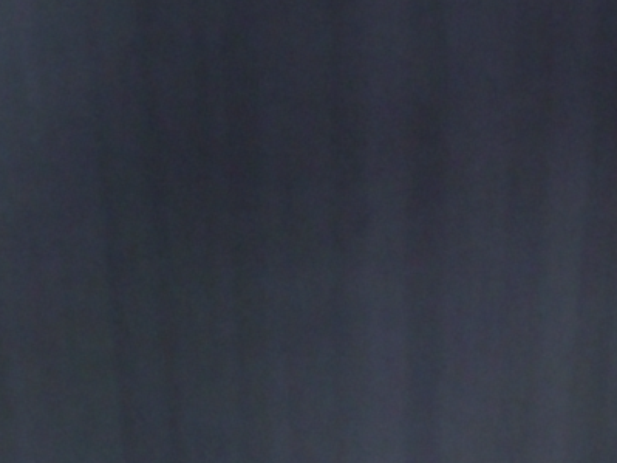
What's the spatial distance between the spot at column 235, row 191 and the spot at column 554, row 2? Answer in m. Approximately 0.069 metres.
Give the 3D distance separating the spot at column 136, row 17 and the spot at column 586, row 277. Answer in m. Approximately 0.099 metres.
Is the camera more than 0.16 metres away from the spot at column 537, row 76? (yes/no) Yes.
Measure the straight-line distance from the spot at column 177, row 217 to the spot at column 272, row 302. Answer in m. Approximately 0.025 metres.
